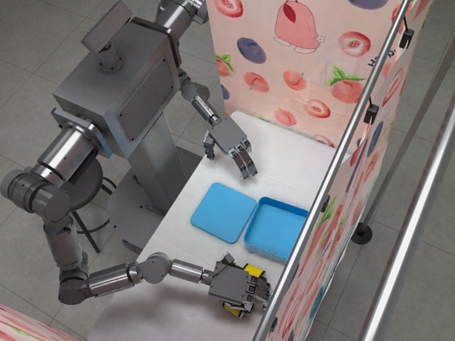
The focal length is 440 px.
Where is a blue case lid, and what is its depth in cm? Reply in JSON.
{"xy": [232, 211], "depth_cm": 155.1}
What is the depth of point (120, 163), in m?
2.582
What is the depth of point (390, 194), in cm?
234.7
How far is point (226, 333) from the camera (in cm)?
136.5
